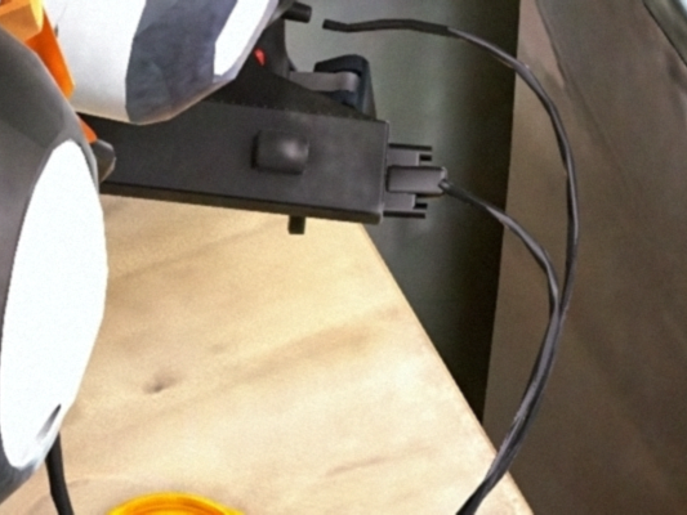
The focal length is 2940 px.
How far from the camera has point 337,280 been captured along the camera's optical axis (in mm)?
1387

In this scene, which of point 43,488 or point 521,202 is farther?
point 521,202

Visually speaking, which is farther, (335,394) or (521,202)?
(521,202)

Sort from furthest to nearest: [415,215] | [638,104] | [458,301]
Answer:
[458,301] > [638,104] > [415,215]

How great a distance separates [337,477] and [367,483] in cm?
1.4

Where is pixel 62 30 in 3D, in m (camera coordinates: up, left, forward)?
(0.074, 0.091, 0.958)

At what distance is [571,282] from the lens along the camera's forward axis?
3.724 ft

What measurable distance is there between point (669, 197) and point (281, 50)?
490 millimetres

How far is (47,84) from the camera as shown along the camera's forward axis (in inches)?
23.91

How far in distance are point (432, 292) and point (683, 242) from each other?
0.532 meters

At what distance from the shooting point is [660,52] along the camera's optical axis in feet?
5.027

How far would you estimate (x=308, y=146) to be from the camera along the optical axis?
1.082 m

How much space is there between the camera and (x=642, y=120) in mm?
1595

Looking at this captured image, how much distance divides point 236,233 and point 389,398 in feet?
0.387

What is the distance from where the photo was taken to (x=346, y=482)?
4.339 ft

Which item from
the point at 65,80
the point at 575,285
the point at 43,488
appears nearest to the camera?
the point at 65,80

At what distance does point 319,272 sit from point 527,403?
0.319 m

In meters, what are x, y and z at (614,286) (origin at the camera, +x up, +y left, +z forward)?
(-0.017, -0.160, 1.741)

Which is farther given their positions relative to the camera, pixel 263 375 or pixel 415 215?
pixel 263 375

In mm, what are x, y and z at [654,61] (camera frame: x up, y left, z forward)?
(103, -163, 1546)

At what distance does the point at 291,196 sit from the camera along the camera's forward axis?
3.537 ft

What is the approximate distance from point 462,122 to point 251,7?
983 millimetres

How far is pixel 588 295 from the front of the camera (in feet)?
5.873
